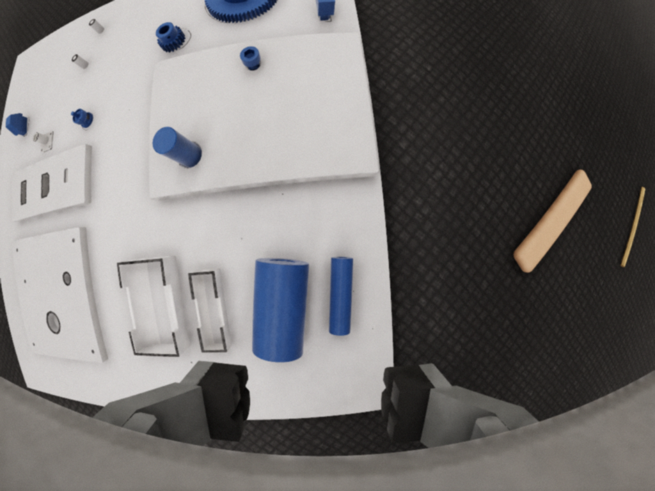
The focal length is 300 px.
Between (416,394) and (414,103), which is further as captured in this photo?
(414,103)

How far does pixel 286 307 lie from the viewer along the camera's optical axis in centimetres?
16.3

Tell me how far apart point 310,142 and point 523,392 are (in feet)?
0.906

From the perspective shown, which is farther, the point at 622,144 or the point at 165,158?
the point at 622,144

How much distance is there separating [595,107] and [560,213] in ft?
0.490

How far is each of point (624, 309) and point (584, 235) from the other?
0.410ft

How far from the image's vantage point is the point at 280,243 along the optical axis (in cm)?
19.2

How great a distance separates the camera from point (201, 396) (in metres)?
0.065

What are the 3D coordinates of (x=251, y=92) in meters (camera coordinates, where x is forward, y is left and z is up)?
(0.172, 0.049, 0.098)

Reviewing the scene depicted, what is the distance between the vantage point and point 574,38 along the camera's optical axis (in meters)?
0.199

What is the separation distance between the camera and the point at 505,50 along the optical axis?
197 mm

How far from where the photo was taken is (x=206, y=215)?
18.9cm

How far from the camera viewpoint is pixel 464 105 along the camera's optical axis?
0.199 m

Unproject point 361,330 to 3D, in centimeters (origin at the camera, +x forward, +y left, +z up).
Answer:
(19.7, -2.3, -5.7)

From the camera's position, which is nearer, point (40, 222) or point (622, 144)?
point (40, 222)

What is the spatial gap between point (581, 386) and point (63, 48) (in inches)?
25.21

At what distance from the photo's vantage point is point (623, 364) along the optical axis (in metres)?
0.222
